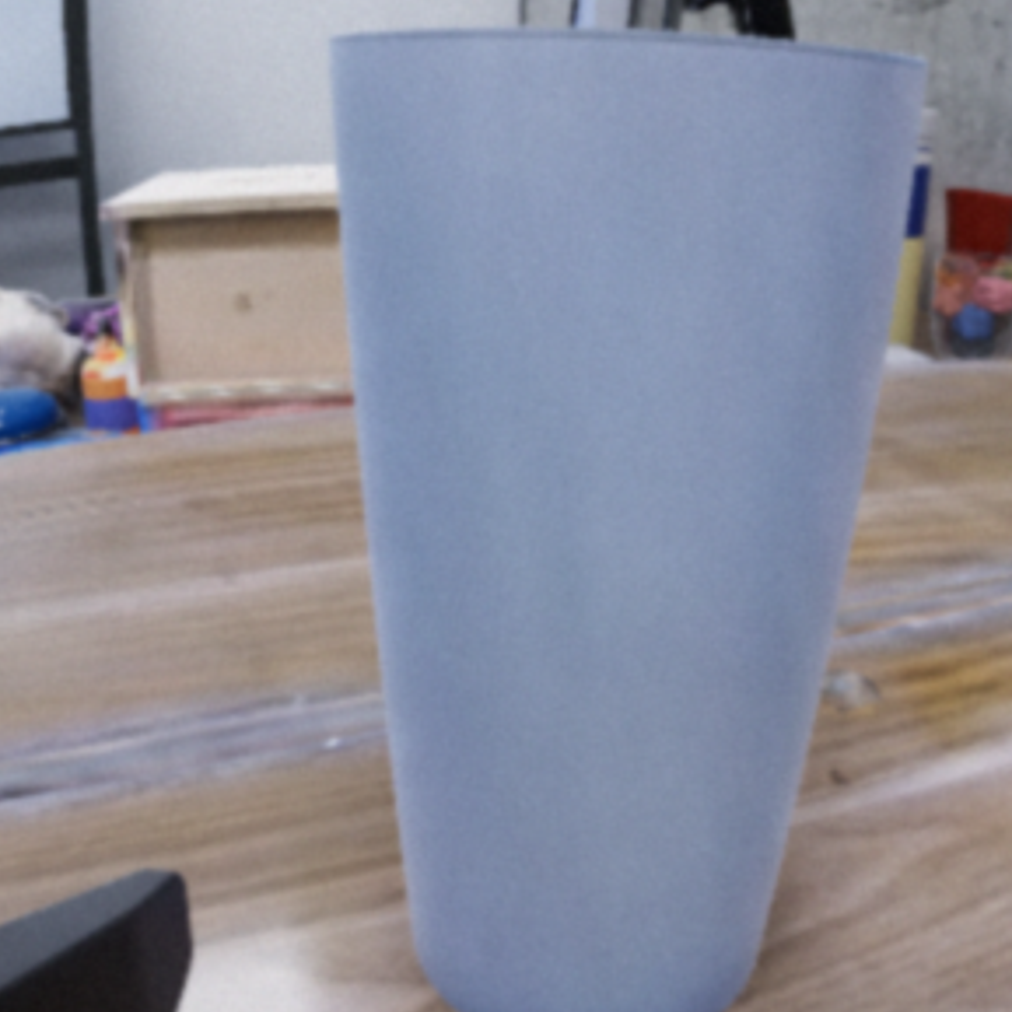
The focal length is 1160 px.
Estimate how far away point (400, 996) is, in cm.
21.8
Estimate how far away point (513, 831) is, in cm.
17.7
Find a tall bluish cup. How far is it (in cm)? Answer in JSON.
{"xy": [614, 225], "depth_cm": 12.7}
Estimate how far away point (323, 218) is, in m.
0.562
